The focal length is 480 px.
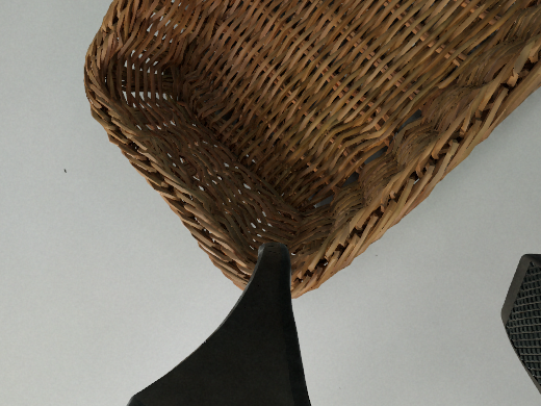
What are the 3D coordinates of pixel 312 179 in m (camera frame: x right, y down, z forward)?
(0.026, -0.014, 0.292)

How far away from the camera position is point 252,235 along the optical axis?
280 millimetres

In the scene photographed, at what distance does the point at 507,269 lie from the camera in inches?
10.78

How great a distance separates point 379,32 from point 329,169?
0.269 ft

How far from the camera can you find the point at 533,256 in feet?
0.40

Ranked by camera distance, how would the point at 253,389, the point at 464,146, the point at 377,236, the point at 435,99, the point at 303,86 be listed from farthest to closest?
the point at 303,86
the point at 435,99
the point at 377,236
the point at 464,146
the point at 253,389

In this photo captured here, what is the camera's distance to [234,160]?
1.022 feet

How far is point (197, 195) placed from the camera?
0.27 m

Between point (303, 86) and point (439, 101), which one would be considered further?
point (303, 86)

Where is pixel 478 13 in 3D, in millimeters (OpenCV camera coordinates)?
(105, -97, 247)

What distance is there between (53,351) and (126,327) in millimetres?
97

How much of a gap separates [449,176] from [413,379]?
129 mm

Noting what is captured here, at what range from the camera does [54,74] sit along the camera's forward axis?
39.1cm

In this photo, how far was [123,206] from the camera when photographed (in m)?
0.38

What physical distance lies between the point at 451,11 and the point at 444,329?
180 millimetres

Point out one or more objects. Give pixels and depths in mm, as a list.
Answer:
- brown wicker basket [537, 21]: 212 mm

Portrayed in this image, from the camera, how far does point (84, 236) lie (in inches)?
15.84

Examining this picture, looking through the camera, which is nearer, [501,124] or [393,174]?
[393,174]
